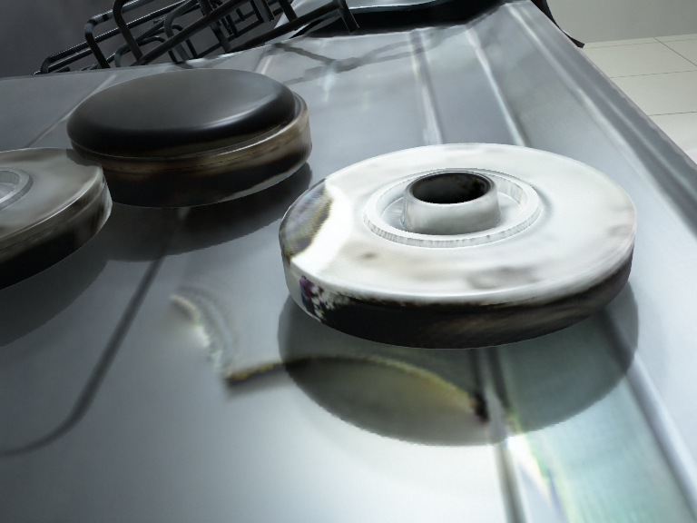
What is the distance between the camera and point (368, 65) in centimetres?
30.3

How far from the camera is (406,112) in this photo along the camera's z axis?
9.70 inches

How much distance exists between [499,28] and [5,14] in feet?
1.74

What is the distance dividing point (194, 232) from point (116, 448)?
0.08 m

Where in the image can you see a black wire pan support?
(346, 12)

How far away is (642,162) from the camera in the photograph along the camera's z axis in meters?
0.17

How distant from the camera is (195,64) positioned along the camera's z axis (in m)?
0.33

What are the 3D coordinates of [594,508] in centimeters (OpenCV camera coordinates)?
(3.4, 3.4, 9.6)

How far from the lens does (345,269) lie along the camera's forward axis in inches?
4.83

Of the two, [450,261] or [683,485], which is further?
[450,261]

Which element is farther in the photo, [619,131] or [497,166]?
[619,131]

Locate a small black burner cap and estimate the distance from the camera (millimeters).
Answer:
(203, 104), 185 millimeters

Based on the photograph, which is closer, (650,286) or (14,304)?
(650,286)

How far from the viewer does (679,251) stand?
0.14 m

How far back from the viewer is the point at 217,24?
312 mm

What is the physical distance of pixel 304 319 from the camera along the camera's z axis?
0.14 m

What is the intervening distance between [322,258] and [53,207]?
2.77 inches

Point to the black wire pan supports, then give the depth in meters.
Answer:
[123, 7], 0.413 meters

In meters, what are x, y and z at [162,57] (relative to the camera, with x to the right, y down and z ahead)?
(-0.214, -0.235, 0.797)

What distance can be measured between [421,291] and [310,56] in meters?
0.24
